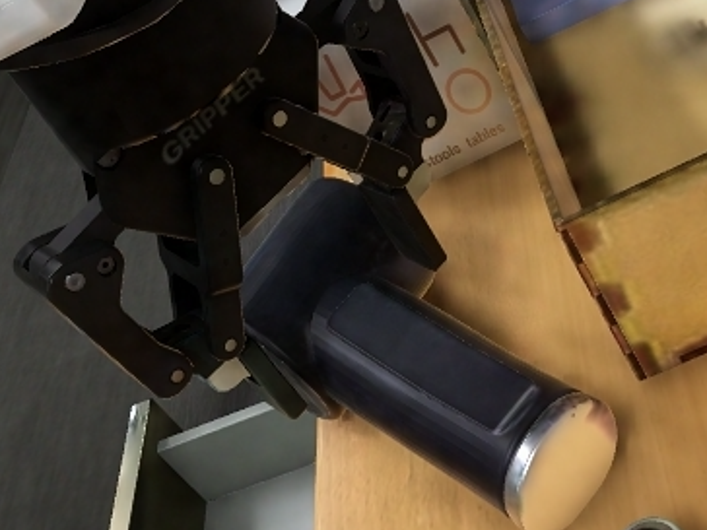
[request] what depth is the spot at <527, 138> at
I need it in cm.
[reply] approximately 38.9 cm
[request] what depth is the spot at <80, 480> at
I need it in cm.
[reply] approximately 210.2 cm
[request] what depth is the spot at <599, 348> at
I need it in cm.
[reply] approximately 41.9 cm
[request] what depth is the spot at <259, 365> at
I need it in cm.
[reply] approximately 38.2 cm
[request] what depth is the spot at <482, 193> at
I need it in cm.
[reply] approximately 51.1 cm
[request] what depth is the spot at <364, 286> at
I need it in cm.
[reply] approximately 42.3 cm
